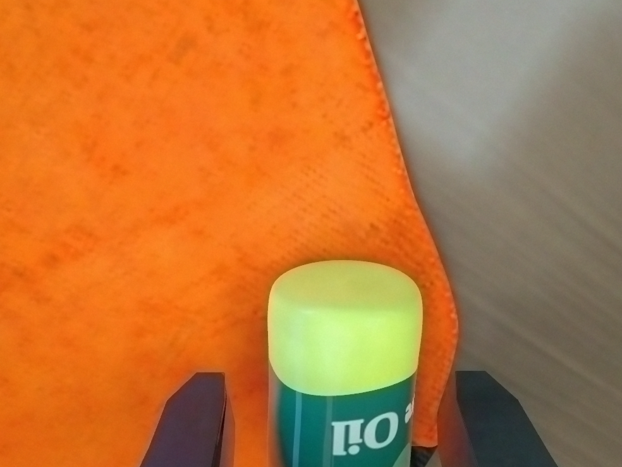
| point [589, 361] camera range | 0.134 m |
| straight-line distance point [533, 207] to point [208, 226] | 0.081 m |
| point [134, 219] distance from lens | 0.105 m |
| depth gap point [560, 298] vs point [214, 89] | 0.028 m |
| point [533, 207] observed depth | 0.117 m |
| point [208, 226] distance to camera | 0.107 m |
